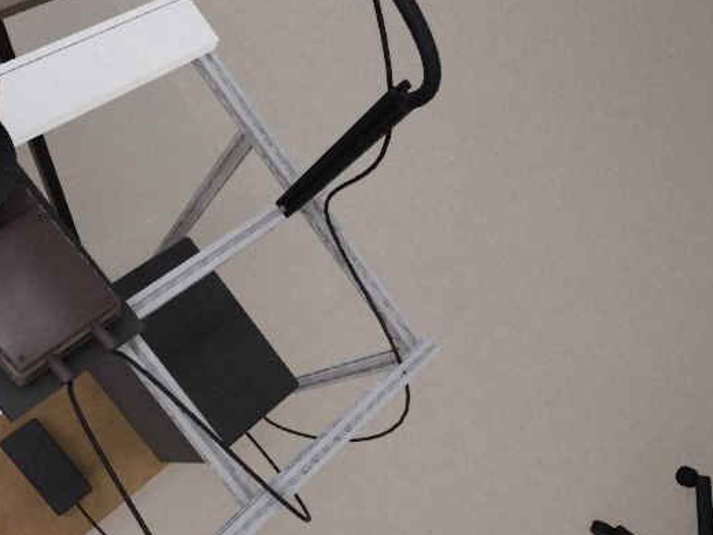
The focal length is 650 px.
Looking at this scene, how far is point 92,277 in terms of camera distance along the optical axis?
1.653ft

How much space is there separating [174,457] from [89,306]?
1.626 feet

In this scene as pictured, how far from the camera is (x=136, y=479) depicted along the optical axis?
102.4 centimetres

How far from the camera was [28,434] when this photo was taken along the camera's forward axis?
3.085 feet

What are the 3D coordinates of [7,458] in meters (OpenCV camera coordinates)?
(-0.518, 0.283, 0.952)

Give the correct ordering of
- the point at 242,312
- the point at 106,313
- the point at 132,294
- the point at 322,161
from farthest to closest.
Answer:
the point at 242,312 → the point at 132,294 → the point at 322,161 → the point at 106,313

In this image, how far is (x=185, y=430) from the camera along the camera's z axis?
0.579 metres

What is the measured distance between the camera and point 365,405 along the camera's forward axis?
0.645m

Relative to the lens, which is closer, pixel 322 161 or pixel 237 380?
pixel 322 161

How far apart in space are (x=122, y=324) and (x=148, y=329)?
255mm

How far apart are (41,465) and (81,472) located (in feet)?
0.228

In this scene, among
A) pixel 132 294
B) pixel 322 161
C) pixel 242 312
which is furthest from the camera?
pixel 242 312

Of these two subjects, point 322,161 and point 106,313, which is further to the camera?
point 322,161

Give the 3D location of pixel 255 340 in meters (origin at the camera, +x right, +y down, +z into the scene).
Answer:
(-0.135, 0.097, 0.860)

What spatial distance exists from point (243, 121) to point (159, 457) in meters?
0.591

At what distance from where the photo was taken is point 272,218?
0.658 metres

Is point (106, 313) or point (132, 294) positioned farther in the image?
point (132, 294)

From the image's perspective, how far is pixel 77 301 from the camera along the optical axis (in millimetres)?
494

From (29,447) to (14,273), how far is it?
0.570 meters

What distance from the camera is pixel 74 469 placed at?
0.956 meters

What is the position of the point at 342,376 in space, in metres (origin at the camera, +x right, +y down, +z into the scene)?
(-0.021, 0.149, 0.881)

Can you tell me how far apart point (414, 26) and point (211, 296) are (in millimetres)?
522

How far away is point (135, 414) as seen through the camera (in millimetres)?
955
